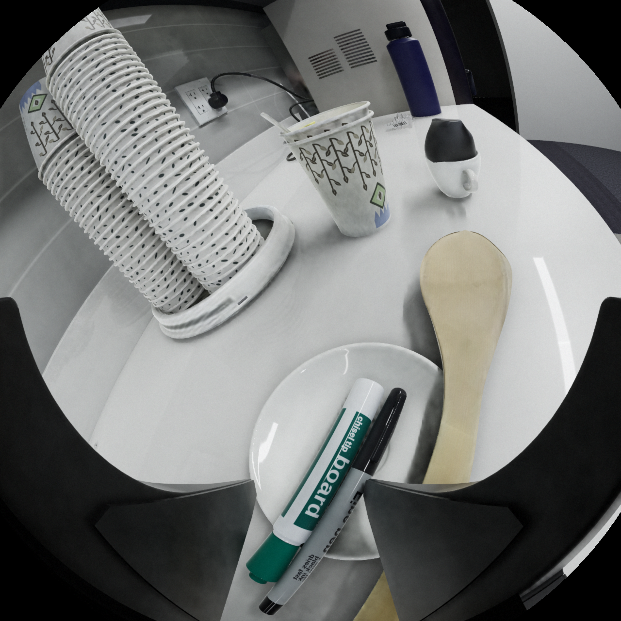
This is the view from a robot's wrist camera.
Operator: Break down the path from the hand to the surface at 142,156 into its three gripper-frame parts. Reply in plain English.
Robot: 14 centimetres left, 19 centimetres up and 9 centimetres forward from the fingertips.
Operator: how much do i slide the jaws over and up or down so they're lined up on the wooden spoon at 457,303
Answer in a sentence.
Robot: The move is 8 centimetres right and 8 centimetres up.
Operator: gripper to the white tray at 265,258: go left or go right? Tell me briefly.
Robot: Left.
Operator: Left or right: which way must the jaws travel to line up with the paper cup at 347,153? Tell me briefly.
Robot: Right!
